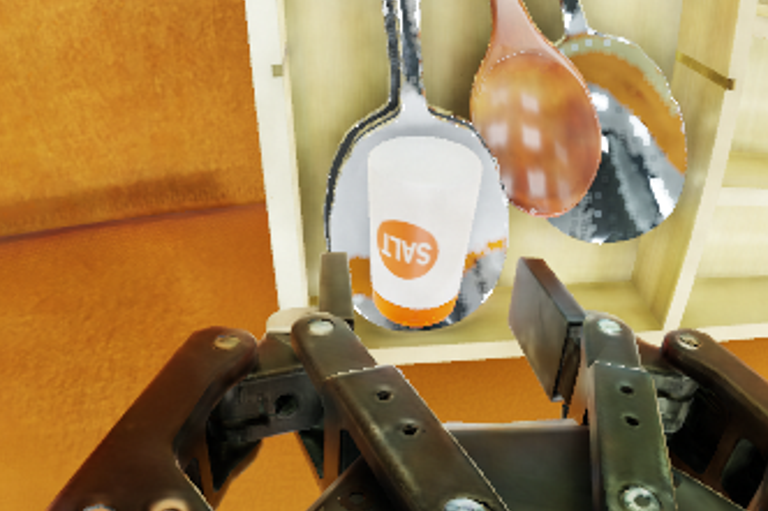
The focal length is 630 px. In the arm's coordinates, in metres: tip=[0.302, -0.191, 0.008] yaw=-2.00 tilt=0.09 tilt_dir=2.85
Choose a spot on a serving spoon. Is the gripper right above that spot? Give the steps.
Serving spoon: pixel (621, 186)
Where the gripper would land: (420, 261)
Error right in the picture ≈ 0.083 m
Error up in the picture ≈ 0.013 m
Picture right, in the arm's axes = (cos(yaw), sin(yaw)) = (cos(-2.00), sin(-2.00)) = (-0.416, -0.909)
Picture up, in the arm's axes = (-sin(yaw), cos(yaw)) = (0.909, -0.416)
Move = error right × picture right + error up × picture up = 0.083 × (-0.416, -0.909) + 0.013 × (0.909, -0.416) = (-0.023, -0.081) m
New position = tip + move = (0.302, -0.191) + (-0.023, -0.081) = (0.279, -0.272) m
Distance to move = √((-0.023)² + (-0.081)²) = 0.084 m
Lined up (within 0.02 m)? 0.084 ≥ 0.02, so no
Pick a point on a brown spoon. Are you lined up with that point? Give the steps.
Brown spoon: pixel (526, 137)
Where the gripper would land: (420, 261)
Error right in the picture ≈ 0.041 m
Error up in the picture ≈ 0.029 m
Picture right, in the arm's axes = (cos(yaw), sin(yaw)) = (cos(-2.00), sin(-2.00)) = (-0.416, -0.909)
Picture up, in the arm's axes = (-sin(yaw), cos(yaw)) = (0.909, -0.416)
Move = error right × picture right + error up × picture up = 0.041 × (-0.416, -0.909) + 0.029 × (0.909, -0.416) = (0.009, -0.049) m
New position = tip + move = (0.302, -0.191) + (0.009, -0.049) = (0.311, -0.240) m
Distance to move = √(0.009² + (-0.049)²) = 0.050 m
Lined up (within 0.02 m)? 0.050 ≥ 0.02, so no
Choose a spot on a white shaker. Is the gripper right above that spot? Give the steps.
White shaker: pixel (445, 186)
Where the gripper would land: (420, 261)
Error right in the picture ≈ 0.004 m
Error up in the picture ≈ 0.026 m
Picture right, in the arm's axes = (cos(yaw), sin(yaw)) = (cos(-2.00), sin(-2.00)) = (-0.416, -0.909)
Picture up, in the arm's axes = (-sin(yaw), cos(yaw)) = (0.909, -0.416)
Move = error right × picture right + error up × picture up = 0.004 × (-0.416, -0.909) + 0.026 × (0.909, -0.416) = (0.022, -0.014) m
New position = tip + move = (0.302, -0.191) + (0.022, -0.014) = (0.324, -0.205) m
Distance to move = √(0.022² + (-0.014)²) = 0.026 m
Lined up (within 0.02 m)? 0.026 ≥ 0.02, so no
